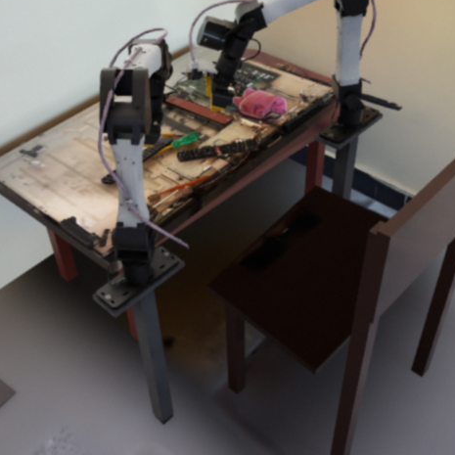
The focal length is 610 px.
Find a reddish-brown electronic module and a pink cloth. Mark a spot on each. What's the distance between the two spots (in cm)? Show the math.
Reddish-brown electronic module: pixel (178, 101), depth ≈ 194.2 cm
Pink cloth: pixel (272, 104), depth ≈ 182.8 cm
Difference in the image plane ≈ 27.7 cm
Depth difference = 194.2 - 182.8 = 11.4 cm
Total distance = √(difference in the image plane² + depth difference²) = √(27.7² + 11.4²) = 30.0 cm
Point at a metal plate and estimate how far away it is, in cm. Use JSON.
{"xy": [224, 138], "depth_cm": 177.9}
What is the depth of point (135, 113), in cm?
117.8
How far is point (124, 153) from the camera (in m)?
1.22
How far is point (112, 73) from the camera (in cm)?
118.1
